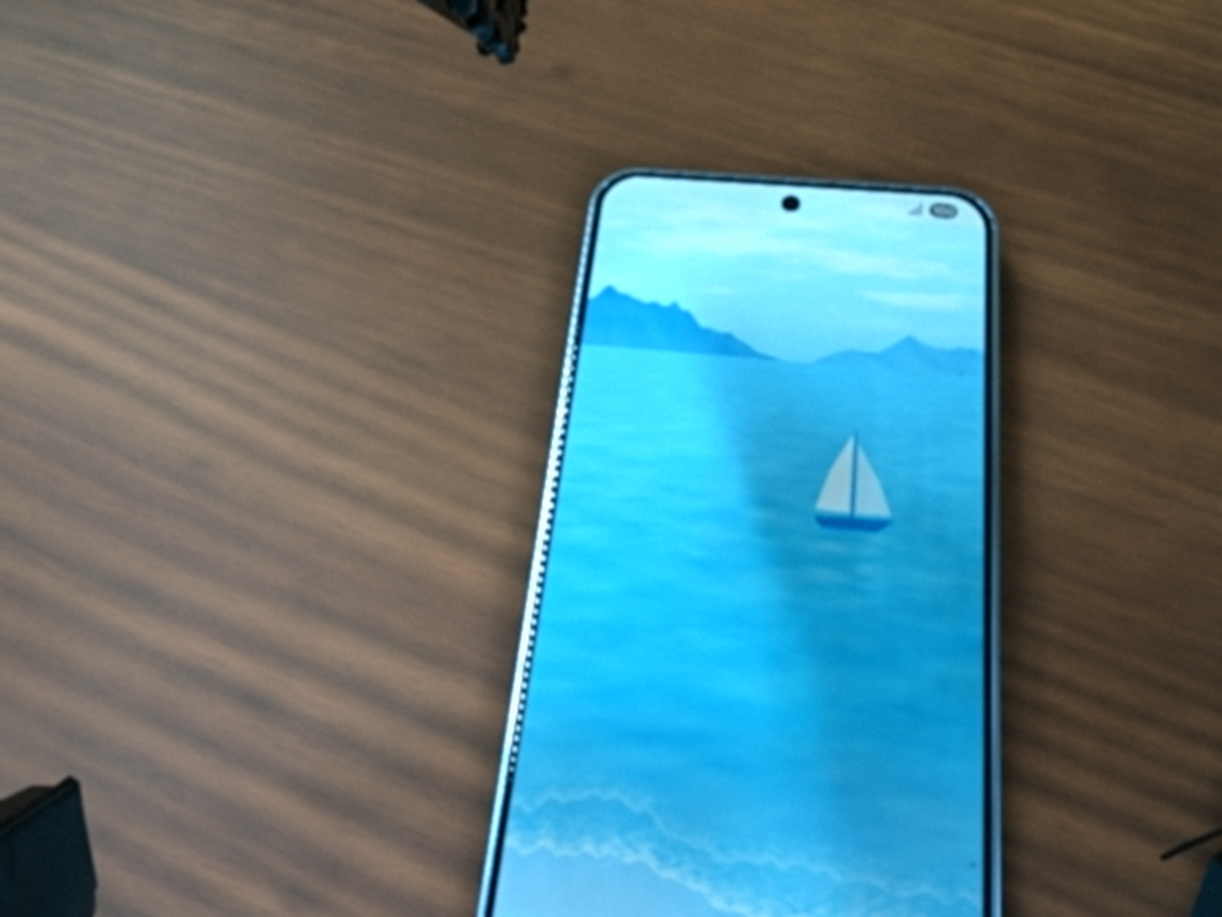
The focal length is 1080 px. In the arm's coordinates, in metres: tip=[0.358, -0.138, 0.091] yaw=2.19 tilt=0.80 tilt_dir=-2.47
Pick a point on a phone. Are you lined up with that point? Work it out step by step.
Phone: pixel (796, 639)
Going straight down, the gripper lands at: (643, 881)
Gap right in the picture ≈ 0.021 m
Gap up in the picture ≈ 0.036 m
Picture right, in the arm's axes = (cos(yaw), sin(yaw)) = (cos(2.19), sin(2.19)) = (-0.580, 0.814)
Picture up, in the arm's axes = (-sin(yaw), cos(yaw)) = (-0.814, -0.580)
Move = gap right × picture right + gap up × picture up = 0.021 × (-0.580, 0.814) + 0.036 × (-0.814, -0.580) = (-0.041, -0.004) m
Target = tip + move = (0.358, -0.138) + (-0.041, -0.004) = (0.317, -0.142) m
Distance to move = √((-0.041)² + (-0.004)²) = 0.041 m
Lined up (within 0.02 m)? 0.041 ≥ 0.02, so no
